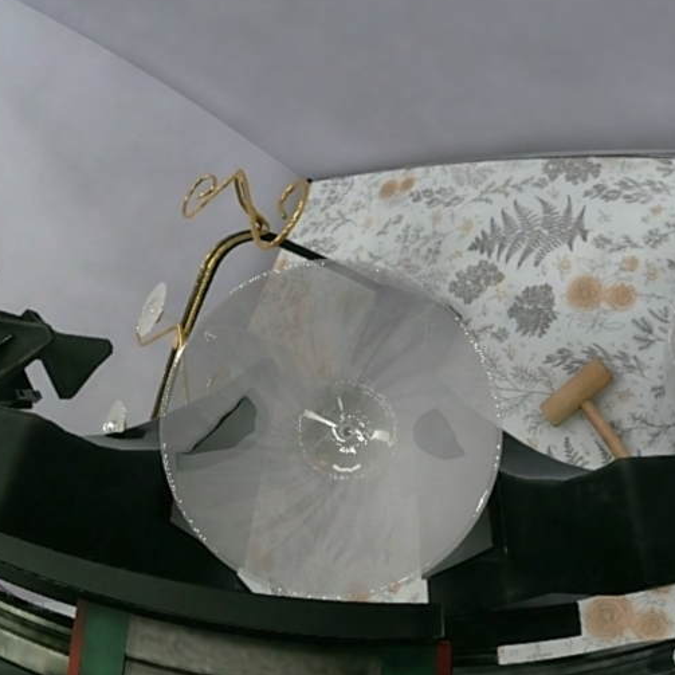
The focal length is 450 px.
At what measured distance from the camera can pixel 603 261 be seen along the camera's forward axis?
0.411 meters

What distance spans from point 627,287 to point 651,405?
12.3 centimetres

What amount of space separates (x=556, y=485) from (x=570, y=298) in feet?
1.439

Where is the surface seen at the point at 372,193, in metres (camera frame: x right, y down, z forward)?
(0.057, -0.241, 0.732)

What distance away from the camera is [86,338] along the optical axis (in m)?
0.372

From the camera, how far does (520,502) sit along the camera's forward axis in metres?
0.059

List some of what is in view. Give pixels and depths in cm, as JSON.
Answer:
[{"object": "wine glass rack", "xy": [235, 239], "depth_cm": 38.4}, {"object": "wooden mallet", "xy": [583, 389], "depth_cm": 36.1}]

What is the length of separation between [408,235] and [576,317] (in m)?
0.289

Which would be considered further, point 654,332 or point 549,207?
point 549,207

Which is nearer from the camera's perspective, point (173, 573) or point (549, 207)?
point (173, 573)

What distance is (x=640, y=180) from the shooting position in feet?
1.316

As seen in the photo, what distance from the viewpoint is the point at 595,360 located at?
14.30 inches

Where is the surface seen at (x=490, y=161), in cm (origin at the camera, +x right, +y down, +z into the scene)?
(20.9, -24.5, 57.0)

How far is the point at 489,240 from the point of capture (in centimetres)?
52.8

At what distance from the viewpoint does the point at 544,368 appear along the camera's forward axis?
0.423 meters

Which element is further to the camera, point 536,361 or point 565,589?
point 536,361

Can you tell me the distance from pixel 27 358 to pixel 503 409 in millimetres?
432

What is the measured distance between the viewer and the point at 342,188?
80.2cm
